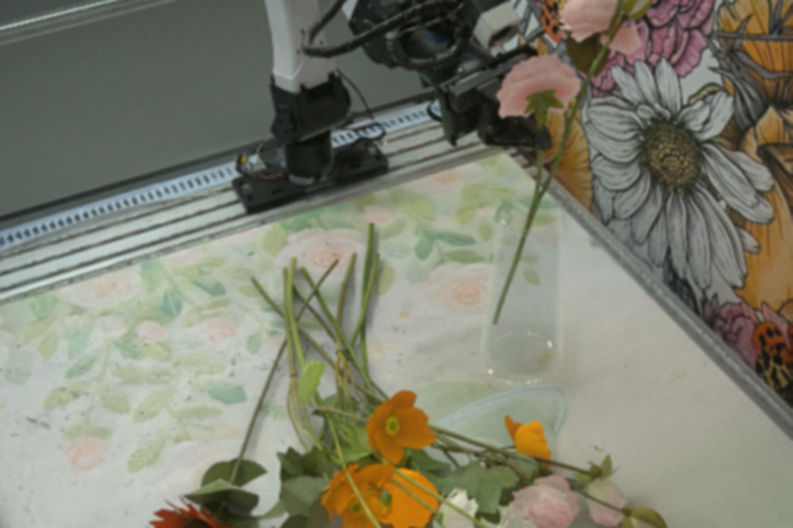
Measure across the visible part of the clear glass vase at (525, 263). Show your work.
Real size ≈ 20.7 cm
Endpoints: (519, 386), (530, 192)
Apparent size = √((530 − 519)² + (386 − 192)²) = 194 px
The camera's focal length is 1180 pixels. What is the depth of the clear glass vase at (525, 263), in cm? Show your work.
Distance = focal length × real size ÷ apparent size = 1180 × 20.7 ÷ 194 = 125.9 cm
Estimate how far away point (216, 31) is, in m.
1.85
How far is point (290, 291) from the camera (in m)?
1.35
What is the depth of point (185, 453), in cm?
121.2
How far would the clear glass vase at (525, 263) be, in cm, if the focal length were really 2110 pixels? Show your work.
Distance = focal length × real size ÷ apparent size = 2110 × 20.7 ÷ 194 = 225.1 cm
